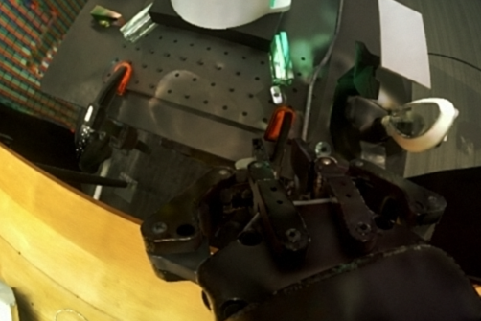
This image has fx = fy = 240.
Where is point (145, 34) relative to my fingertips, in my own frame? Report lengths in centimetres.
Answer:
16.0 cm left, 9.2 cm up, 20.8 cm forward.
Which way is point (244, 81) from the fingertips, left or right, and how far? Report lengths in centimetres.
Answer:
1.4 cm left.
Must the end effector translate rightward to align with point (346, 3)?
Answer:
Yes.
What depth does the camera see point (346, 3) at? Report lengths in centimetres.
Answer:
35.1 cm.
